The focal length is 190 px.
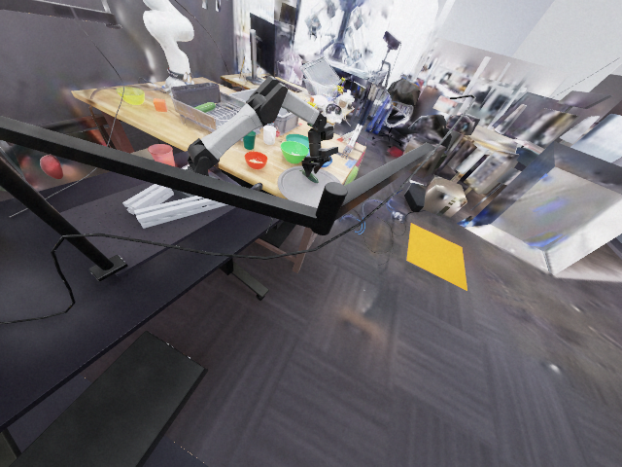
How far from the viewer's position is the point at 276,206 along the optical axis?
0.714 ft

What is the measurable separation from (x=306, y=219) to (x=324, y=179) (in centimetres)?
85.0

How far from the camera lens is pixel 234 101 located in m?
1.182

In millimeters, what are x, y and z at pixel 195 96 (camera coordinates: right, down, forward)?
(-646, -766, 1062)

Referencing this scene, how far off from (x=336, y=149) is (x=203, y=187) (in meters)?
0.752

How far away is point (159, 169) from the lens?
8.40 inches

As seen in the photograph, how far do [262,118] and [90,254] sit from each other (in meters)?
0.572

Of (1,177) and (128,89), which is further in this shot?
(128,89)

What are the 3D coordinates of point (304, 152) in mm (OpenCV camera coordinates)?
(-36, -465, 1084)

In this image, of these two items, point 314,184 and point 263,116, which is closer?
point 263,116

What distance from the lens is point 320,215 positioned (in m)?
0.214

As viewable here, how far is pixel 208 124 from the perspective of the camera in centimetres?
98.4

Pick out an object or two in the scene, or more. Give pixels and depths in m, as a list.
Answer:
- yellow translucent bowl [134, 98]: 1.046 m
- red bowl [259, 158]: 0.975 m
- green bowl [293, 147]: 1.096 m

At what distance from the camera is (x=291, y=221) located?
9.05 inches

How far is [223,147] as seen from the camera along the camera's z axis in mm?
631

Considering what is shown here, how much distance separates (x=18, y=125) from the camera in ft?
0.684

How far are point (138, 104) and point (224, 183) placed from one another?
1410 millimetres
